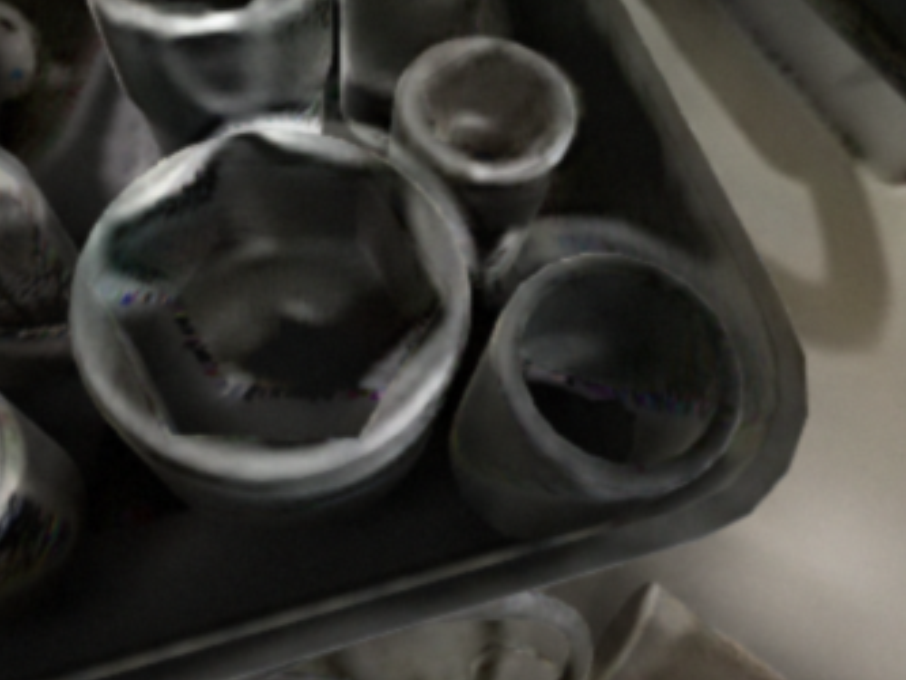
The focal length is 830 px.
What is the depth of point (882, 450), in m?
0.097
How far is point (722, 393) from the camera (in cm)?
6.5
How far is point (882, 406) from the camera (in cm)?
10.0
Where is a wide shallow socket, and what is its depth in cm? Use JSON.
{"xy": [273, 254], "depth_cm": 9.2}
